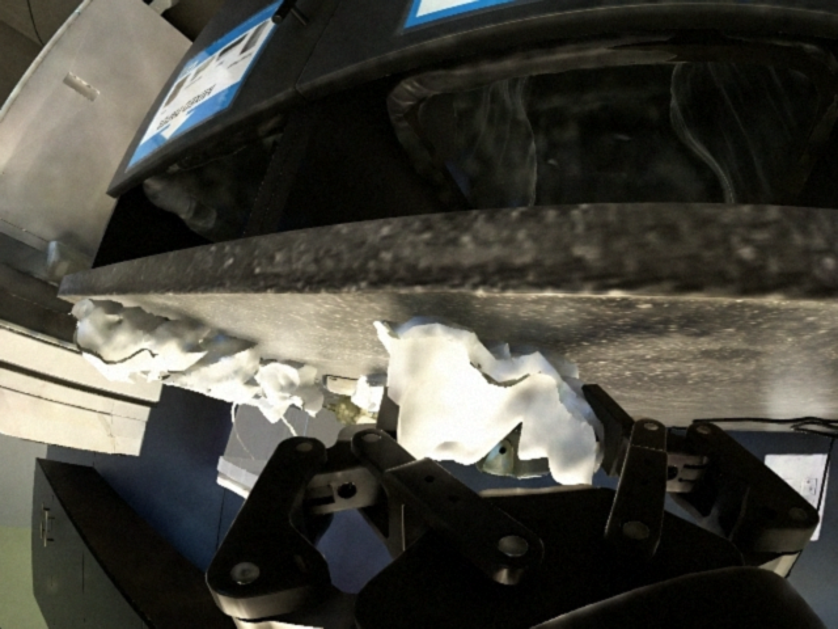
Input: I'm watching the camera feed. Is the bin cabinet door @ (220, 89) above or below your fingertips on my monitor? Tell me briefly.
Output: In the image, the bin cabinet door @ (220, 89) is above the fingertips.
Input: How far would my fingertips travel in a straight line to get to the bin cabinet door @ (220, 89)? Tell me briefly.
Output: That's about 16.6 inches.
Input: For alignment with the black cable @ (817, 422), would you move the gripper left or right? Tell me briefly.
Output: Going by the photo, right.
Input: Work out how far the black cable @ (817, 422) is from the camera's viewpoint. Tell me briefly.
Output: About 11.9 inches.
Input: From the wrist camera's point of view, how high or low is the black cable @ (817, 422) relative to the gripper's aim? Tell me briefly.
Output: Move 4.5 inches down.
